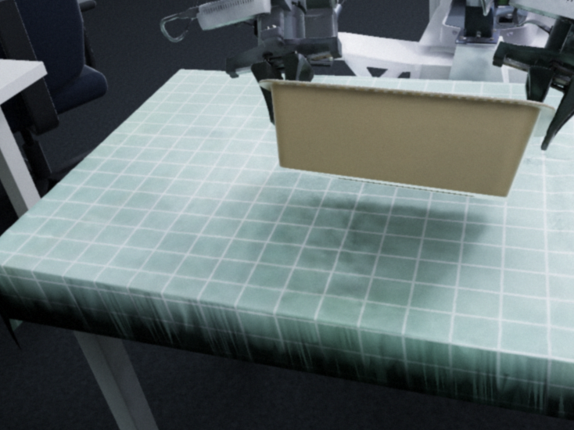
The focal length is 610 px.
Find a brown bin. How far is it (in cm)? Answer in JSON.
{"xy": [334, 127], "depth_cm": 63.9}
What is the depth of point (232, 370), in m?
1.537
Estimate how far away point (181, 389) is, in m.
1.506
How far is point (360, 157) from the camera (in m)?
0.636
